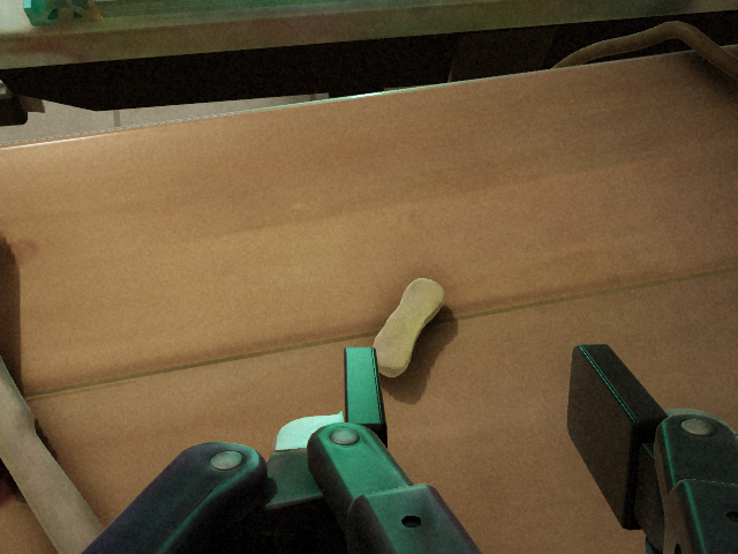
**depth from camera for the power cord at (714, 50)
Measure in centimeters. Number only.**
26.9

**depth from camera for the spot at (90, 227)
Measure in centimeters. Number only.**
24.2

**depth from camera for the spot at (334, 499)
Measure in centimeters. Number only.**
11.1

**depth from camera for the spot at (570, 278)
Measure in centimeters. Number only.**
24.5

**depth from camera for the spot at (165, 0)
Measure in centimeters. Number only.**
42.3

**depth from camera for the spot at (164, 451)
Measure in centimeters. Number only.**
21.9

